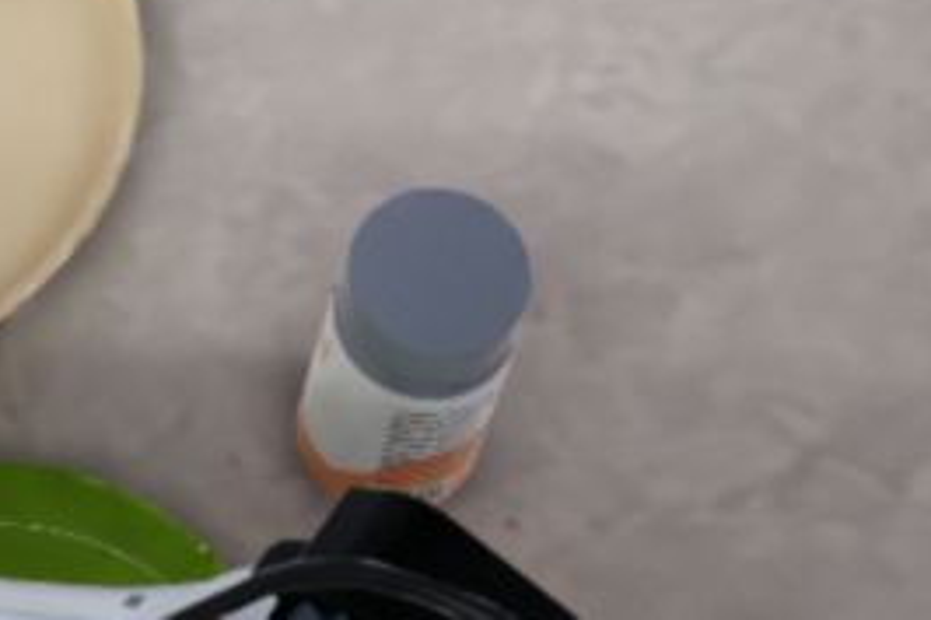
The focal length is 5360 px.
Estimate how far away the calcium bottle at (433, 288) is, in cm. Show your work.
Real span ≈ 5.2 cm
Edges: (404, 377), (466, 192)
Apparent span = √((466 - 404)² + (377 - 192)²) = 195 px
Distance = focal length · real span / apparent span = 5360 · 5.2 / 195 = 142.9 cm
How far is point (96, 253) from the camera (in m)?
1.51
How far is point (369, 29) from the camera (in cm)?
155.5
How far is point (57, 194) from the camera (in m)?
1.51
